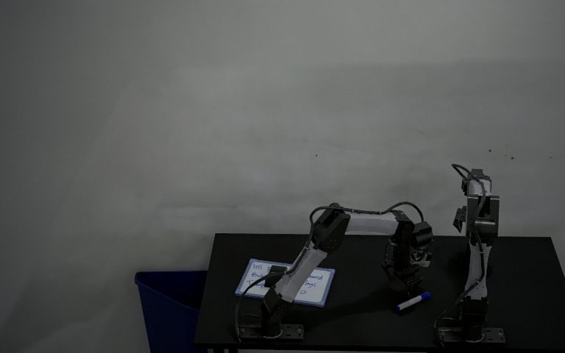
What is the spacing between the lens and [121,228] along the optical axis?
11.331 ft

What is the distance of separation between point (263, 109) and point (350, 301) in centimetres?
70.1

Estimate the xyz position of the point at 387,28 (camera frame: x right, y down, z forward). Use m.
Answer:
(0.334, -0.472, 3.010)

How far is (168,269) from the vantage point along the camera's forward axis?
3538 millimetres

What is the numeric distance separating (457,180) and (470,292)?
567 millimetres

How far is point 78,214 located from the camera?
3.432m

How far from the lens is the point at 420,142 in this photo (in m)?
3.212

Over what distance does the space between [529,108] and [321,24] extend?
749 mm

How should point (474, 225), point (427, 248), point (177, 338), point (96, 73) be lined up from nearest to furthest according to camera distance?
point (474, 225), point (427, 248), point (96, 73), point (177, 338)

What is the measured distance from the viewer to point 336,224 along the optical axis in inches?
109.27

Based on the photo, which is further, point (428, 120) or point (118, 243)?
point (118, 243)

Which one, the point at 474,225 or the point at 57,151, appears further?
the point at 57,151

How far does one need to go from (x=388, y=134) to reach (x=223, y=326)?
84.8cm

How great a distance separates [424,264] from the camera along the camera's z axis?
3035 millimetres

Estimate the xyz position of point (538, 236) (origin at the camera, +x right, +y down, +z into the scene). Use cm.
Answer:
(91.4, 21.4, 338.2)

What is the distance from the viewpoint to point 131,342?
372.9 cm

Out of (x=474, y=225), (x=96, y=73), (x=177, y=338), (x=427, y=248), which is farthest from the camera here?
(x=177, y=338)

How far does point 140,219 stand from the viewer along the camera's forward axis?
3.430m

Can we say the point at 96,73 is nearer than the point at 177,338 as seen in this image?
Yes

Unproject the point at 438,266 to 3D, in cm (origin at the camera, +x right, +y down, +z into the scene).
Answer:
(53.3, 30.9, 323.9)

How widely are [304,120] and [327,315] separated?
659 millimetres

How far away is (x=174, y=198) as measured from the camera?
3377 mm

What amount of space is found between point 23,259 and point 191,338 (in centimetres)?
70.7
